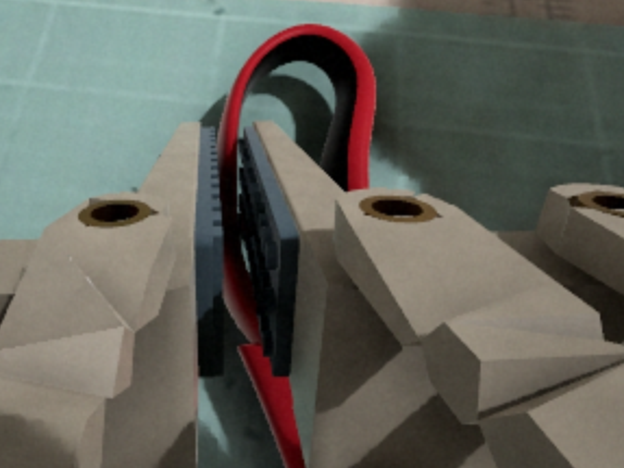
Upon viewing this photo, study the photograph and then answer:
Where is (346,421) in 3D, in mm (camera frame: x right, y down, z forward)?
(2, 17, 43)

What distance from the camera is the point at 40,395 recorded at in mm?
19

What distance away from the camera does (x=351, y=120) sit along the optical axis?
0.105 meters

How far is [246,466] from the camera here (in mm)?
92

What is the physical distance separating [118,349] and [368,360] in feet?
0.078

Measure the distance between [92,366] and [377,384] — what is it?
0.027 metres

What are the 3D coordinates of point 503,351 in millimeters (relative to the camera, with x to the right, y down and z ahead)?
(8, 6, 25)

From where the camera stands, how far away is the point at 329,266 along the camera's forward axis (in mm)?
41

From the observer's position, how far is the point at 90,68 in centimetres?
11.8

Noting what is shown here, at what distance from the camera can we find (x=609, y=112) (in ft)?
0.468

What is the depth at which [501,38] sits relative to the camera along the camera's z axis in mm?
146

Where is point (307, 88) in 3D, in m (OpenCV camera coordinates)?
(-0.004, -0.039, 0.129)

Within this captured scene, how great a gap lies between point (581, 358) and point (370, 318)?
1.6 cm

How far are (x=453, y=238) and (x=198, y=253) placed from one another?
0.079ft

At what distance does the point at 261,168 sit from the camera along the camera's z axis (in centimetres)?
7.0

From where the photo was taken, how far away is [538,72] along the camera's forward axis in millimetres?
144
